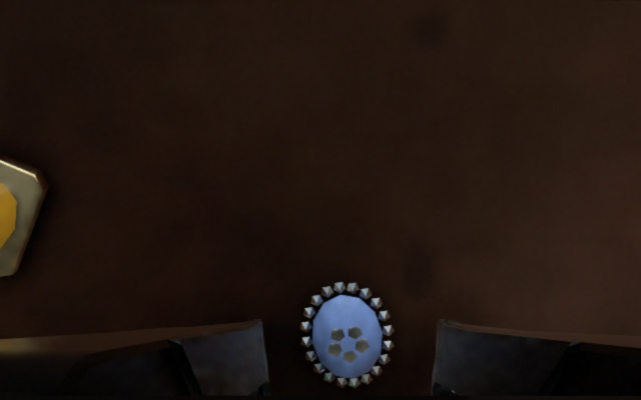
Estimate how far the spot at pixel 347,367 lies from the blue oval cameo pendant at 354,327 in the physical scene. In cm, please. Leave out the unit.
0.8
what depth is the spot at pixel 591,386 at
In cm, please. Leave out the unit.
5.4
What is the depth value of the blue oval cameo pendant at 354,327? In cm, please. Leave out the unit.
11.5
From where this photo was taken, how far away is the spot at pixel 341,363? In cm, please. Leave out the unit.
11.7
the depth at the spot at pixel 18,202? In cm, please. Leave out the unit.
11.0
How far into the scene is the spot at pixel 347,367, counting from the camera? In cm, please. Leave out the unit.
11.7
